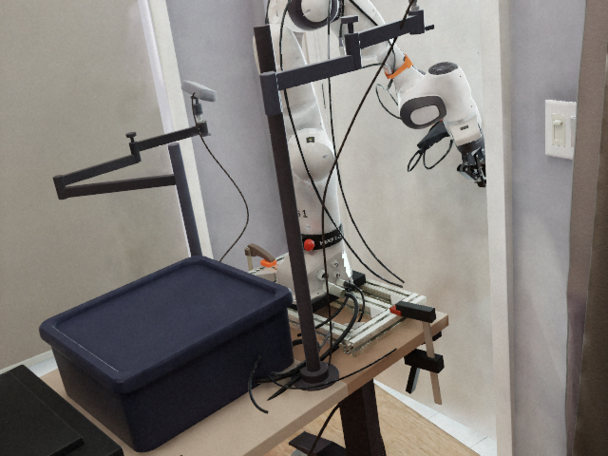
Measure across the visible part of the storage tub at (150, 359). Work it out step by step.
Actual size: about 51.4 cm
Edges: (70, 398), (292, 296)
Size in the image = sqrt((292 - 70)^2 + (398 - 296)^2) = 244 px
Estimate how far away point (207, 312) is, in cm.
147.2
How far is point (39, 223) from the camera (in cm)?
210.6
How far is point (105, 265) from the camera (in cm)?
226.2
